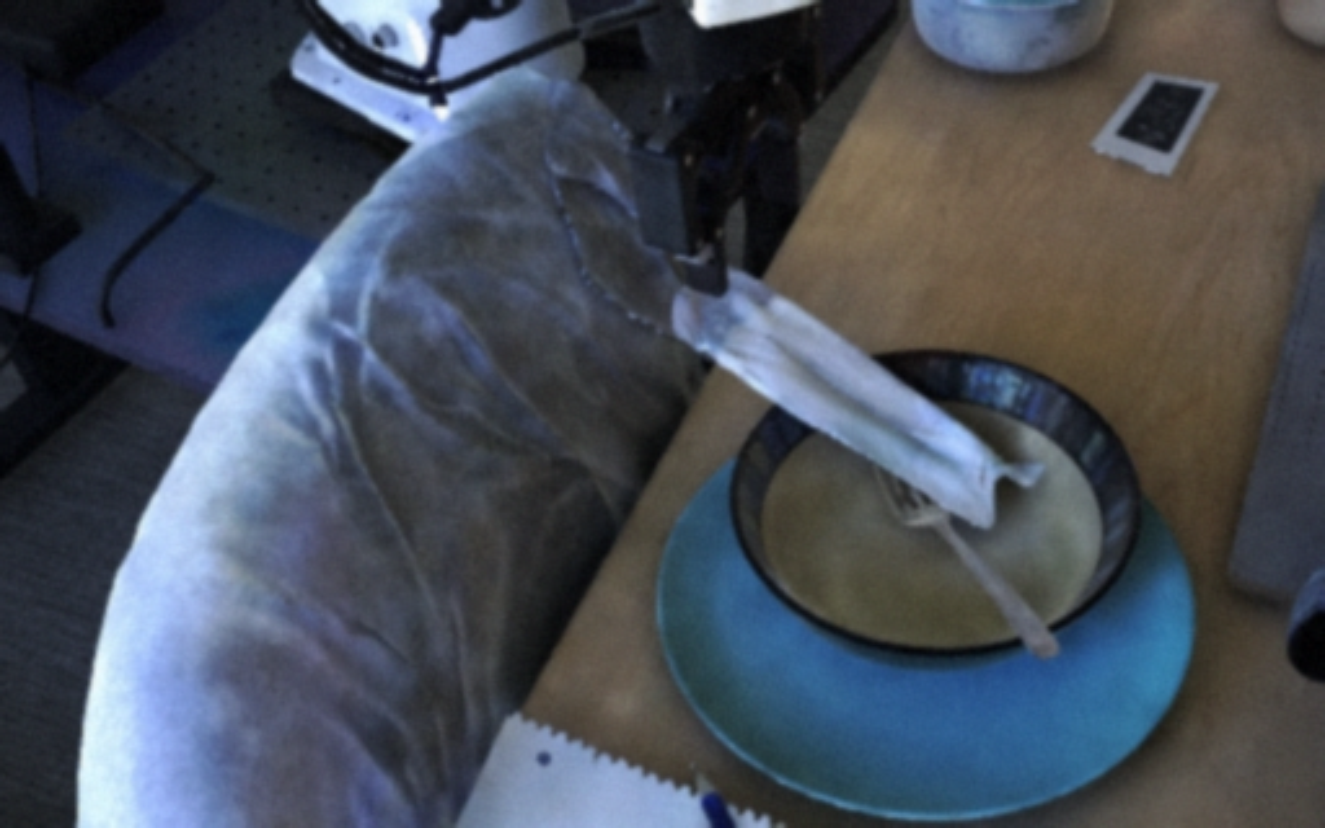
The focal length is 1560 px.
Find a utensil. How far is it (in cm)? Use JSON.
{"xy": [1007, 599], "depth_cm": 71.9}
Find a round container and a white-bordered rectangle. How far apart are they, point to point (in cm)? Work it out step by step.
Round container: pixel (987, 42), depth ≈ 109.2 cm
White-bordered rectangle: pixel (1139, 141), depth ≈ 104.4 cm
Difference in the image plane ≈ 12.0 cm
Depth difference = 109.2 − 104.4 = 4.8 cm
Distance = √(difference in the image plane² + depth difference²) = √(12.0² + 4.8²) = 12.9 cm
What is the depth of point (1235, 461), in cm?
84.9
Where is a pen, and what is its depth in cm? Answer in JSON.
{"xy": [718, 808], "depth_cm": 70.5}
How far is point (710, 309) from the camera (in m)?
0.823
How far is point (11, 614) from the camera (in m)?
1.852
